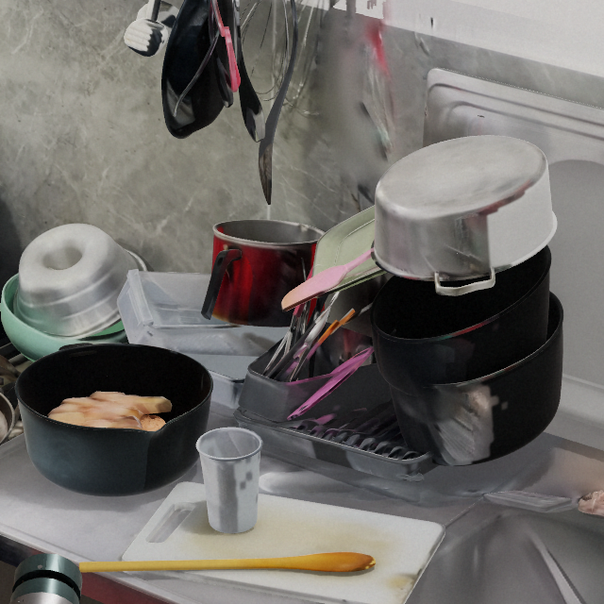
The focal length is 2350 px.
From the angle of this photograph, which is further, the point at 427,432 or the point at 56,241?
the point at 56,241

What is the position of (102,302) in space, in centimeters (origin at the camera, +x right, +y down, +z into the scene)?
(-24.5, 0.1, 288.7)

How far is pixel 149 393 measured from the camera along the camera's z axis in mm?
2661

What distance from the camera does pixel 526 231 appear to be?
242.6 centimetres

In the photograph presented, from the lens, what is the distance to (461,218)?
239.6 centimetres

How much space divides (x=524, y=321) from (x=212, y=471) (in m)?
0.371

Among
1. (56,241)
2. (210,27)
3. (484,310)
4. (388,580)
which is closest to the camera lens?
(388,580)

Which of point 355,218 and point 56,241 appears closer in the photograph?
point 355,218

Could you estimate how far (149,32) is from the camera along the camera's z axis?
2.519 m

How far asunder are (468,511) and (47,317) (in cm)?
64.8

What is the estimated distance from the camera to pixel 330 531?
2.456 meters

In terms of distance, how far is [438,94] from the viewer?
262.9 cm

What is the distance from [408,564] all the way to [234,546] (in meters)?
0.180

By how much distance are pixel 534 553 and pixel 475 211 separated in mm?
398

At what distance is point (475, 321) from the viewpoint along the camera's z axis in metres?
2.686

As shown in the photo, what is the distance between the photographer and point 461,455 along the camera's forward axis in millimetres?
2526

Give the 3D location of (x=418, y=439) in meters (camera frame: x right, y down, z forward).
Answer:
(0.126, 0.149, 2.553)
